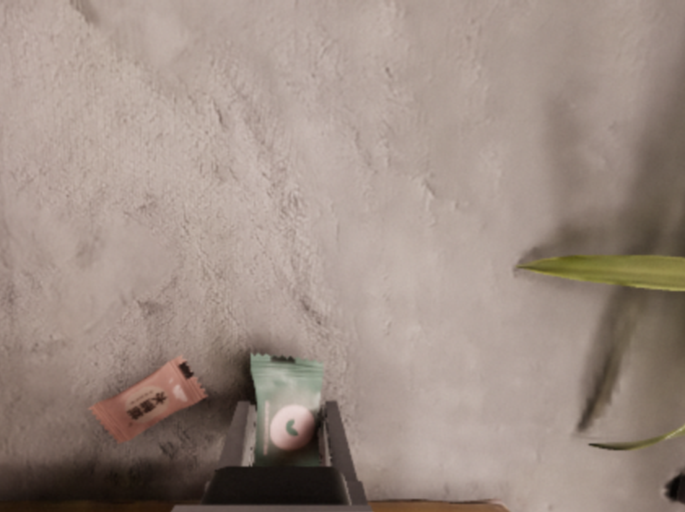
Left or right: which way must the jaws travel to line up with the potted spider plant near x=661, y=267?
right

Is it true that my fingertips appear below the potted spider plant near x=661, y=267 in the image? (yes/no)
Yes.

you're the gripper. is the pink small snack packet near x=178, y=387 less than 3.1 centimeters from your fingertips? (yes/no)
No.

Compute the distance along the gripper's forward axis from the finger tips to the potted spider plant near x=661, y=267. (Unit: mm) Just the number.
10

